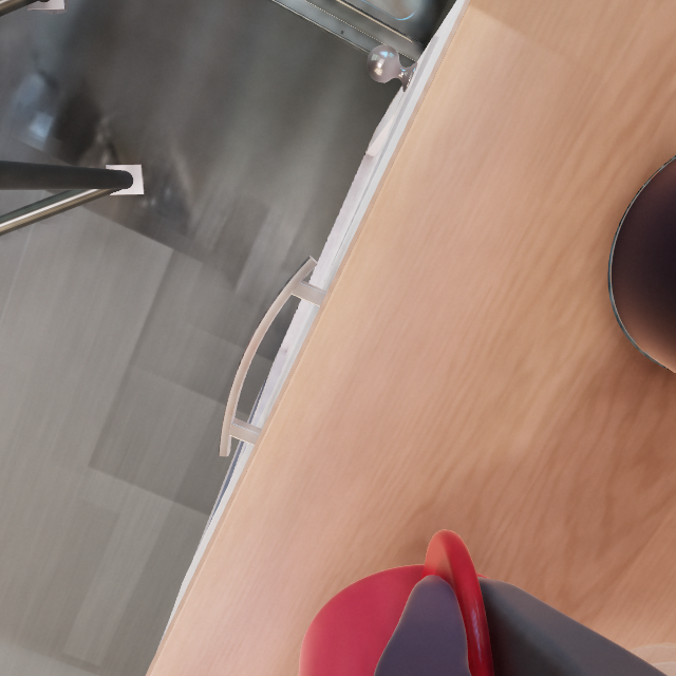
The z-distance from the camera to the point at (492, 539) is 216 mm.
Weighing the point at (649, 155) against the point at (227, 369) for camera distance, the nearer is the point at (649, 155).
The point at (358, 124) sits 1034 mm from the camera.
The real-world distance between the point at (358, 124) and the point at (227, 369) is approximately 542 mm.
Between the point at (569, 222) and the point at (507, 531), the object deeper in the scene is the point at (507, 531).
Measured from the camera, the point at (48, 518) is 1235 mm away.
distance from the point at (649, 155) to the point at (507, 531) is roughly 142 mm
